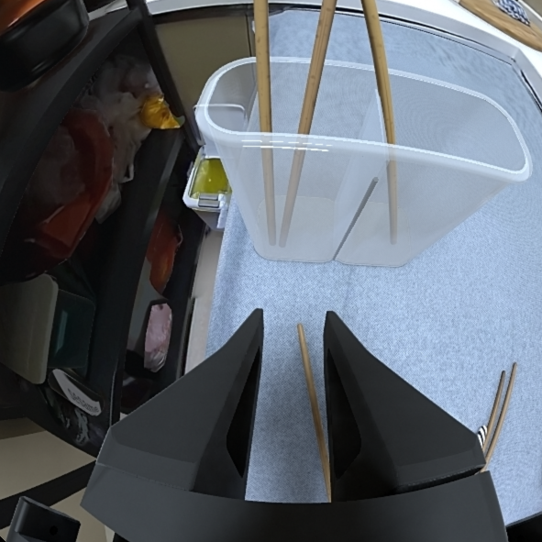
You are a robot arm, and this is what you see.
Q: depth of the tan wooden chopstick at <306, 367>
Report lengths in millimeters. Format: JSON
A: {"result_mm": 212}
Q: Can you tell how far the black casserole at <39, 49> is from the camera in millimeters? Format: JSON
A: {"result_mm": 233}
Q: Report the depth value at point <32, 181>. Report lengths in millimeters. Format: JSON
A: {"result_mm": 414}
Q: Let me check the distance from the dark red-orange bag at <163, 269> to the black casserole at <39, 49>. Report lengths in millimeters. Format: JSON
A: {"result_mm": 756}
Q: What's the depth of the dark red-orange bag at <163, 269> in this frame in millimeters? Format: JSON
A: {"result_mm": 910}
Q: From where this photo was taken, how far away is point <89, 251> in millimeters? Format: JSON
A: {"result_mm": 635}
Q: Which of point <90, 195> and point <142, 260> is at the front, depth-wise? Format: JSON
A: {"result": "point <90, 195>"}
